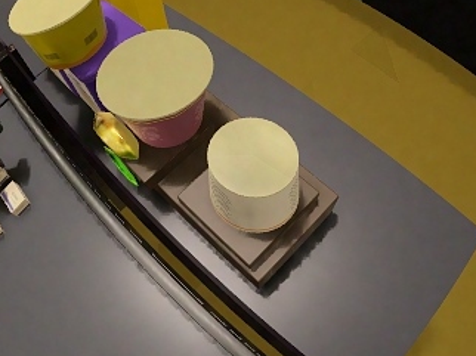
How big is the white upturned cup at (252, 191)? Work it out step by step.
Actual span ≈ 14.3 cm
Endpoints: (252, 118), (252, 231)
Apparent span = 231 - 118 = 113 px
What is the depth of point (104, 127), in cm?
49.8
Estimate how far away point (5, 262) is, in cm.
53.5
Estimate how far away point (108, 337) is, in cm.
49.8
